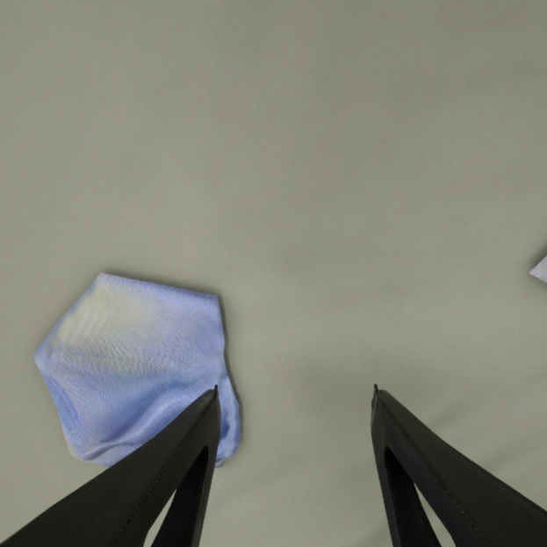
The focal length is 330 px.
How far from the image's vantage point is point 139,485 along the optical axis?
6.5 centimetres

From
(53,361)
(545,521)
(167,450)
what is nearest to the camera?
(545,521)

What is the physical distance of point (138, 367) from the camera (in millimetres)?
191

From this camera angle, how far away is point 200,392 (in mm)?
194

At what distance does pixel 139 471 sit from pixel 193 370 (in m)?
0.118

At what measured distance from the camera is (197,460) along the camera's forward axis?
0.103m

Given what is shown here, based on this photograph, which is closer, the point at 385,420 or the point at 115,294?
the point at 385,420

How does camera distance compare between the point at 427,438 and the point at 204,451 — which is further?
the point at 204,451

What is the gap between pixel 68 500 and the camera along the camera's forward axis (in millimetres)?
61

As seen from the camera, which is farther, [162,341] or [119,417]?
[119,417]

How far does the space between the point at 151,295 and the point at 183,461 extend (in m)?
0.111

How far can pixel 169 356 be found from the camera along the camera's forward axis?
183 millimetres

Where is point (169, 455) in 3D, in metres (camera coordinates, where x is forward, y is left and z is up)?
(0.075, 0.024, -0.042)

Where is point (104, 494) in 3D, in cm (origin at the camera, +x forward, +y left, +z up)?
(6.2, 3.2, -4.2)

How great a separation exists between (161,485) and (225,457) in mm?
170

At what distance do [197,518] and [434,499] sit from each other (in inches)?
2.51

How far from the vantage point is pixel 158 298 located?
177mm

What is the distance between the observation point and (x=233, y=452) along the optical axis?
0.216m

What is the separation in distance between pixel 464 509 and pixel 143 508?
5.8 cm

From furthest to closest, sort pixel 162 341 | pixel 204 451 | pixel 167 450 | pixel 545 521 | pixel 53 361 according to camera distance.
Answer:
pixel 53 361
pixel 162 341
pixel 204 451
pixel 167 450
pixel 545 521

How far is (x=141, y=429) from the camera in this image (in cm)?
20.7

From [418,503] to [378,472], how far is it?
0.55 inches

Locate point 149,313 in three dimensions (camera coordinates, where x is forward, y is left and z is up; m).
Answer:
(0.177, 0.065, -0.022)
